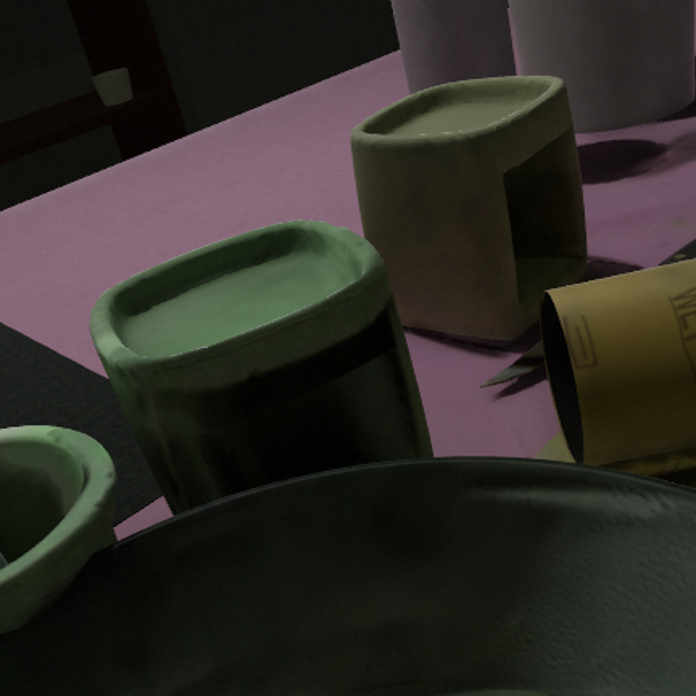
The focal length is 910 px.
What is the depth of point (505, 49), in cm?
54.2
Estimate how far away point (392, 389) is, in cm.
27.3
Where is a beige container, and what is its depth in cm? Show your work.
Position in the image: (439, 229)
Edge pixels: (362, 227), (582, 196)
Size in pixels = sqrt((582 - 362)**2 + (227 - 196)**2) = 222 px
Actual size ~ 10.4 cm
Distance from the camera = focal length * actual size / size in pixels = 910 * 10.4 / 222 = 42.6 cm
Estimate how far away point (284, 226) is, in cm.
30.8
